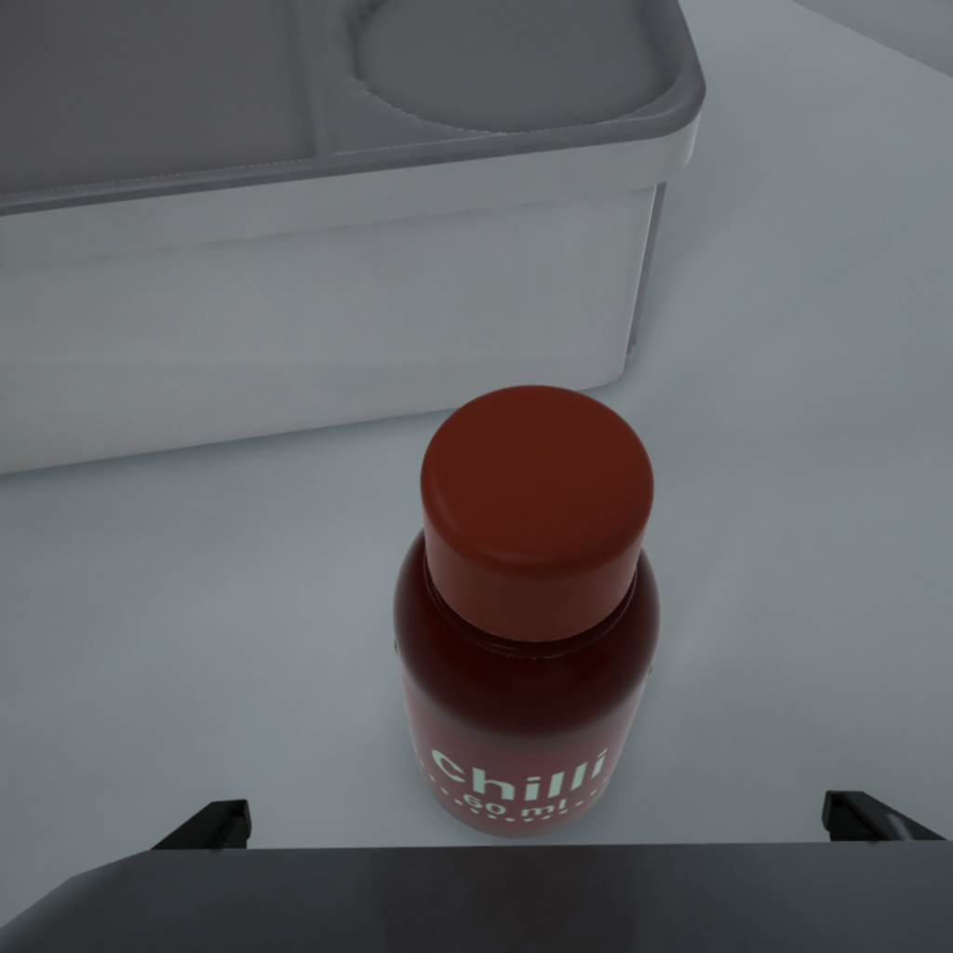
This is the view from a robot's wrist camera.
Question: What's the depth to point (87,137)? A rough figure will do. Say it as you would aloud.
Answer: nineteen centimetres

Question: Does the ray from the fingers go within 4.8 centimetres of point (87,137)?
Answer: no

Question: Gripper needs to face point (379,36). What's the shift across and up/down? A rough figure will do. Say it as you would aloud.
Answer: left three centimetres; up ten centimetres

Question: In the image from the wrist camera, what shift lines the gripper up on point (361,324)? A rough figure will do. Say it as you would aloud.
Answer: left four centimetres; up three centimetres

